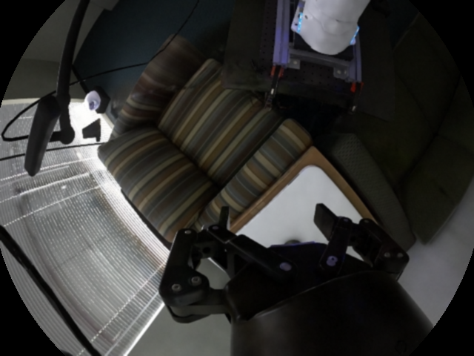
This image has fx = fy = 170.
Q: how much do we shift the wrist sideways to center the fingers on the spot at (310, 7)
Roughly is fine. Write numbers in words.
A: Five inches to the right
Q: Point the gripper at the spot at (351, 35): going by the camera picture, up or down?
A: Up
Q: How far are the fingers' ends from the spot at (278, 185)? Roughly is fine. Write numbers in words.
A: Eighteen inches
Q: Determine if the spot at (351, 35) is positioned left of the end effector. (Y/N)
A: N
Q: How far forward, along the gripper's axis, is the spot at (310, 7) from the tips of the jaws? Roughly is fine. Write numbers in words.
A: Five inches
